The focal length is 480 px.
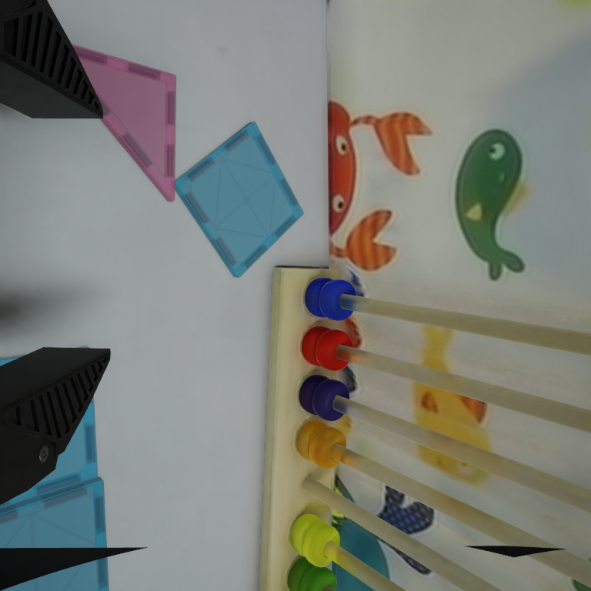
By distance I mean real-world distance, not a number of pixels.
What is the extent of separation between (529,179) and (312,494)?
264 mm

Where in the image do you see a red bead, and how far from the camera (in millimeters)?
(326, 345), 338 millimeters

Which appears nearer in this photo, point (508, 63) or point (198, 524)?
point (508, 63)

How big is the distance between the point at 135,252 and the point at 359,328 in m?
0.181

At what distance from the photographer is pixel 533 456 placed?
0.273 metres

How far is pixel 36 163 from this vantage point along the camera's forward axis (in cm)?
24.2

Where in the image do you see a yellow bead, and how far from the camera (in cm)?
(320, 532), 35.3 cm

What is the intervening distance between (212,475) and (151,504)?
45 millimetres

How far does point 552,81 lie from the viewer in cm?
25.0

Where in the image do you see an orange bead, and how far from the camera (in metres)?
(317,450), 0.344 metres

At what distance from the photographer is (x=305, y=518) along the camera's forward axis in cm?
36.9

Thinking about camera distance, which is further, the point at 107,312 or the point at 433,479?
the point at 433,479

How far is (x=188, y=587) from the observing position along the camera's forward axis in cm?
32.5

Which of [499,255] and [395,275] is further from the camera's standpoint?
[395,275]

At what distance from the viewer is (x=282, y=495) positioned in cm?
36.1

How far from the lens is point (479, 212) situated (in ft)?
0.954

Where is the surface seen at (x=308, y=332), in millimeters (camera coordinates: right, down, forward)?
(9, 27, 357)

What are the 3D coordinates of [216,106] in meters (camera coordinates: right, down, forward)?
(-0.050, -0.121, 0.307)

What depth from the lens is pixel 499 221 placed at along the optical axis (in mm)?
282

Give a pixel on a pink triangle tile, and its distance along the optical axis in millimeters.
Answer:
[121,85], 261 millimeters

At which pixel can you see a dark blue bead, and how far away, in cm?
(327, 395), 34.1 cm

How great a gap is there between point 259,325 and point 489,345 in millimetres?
154
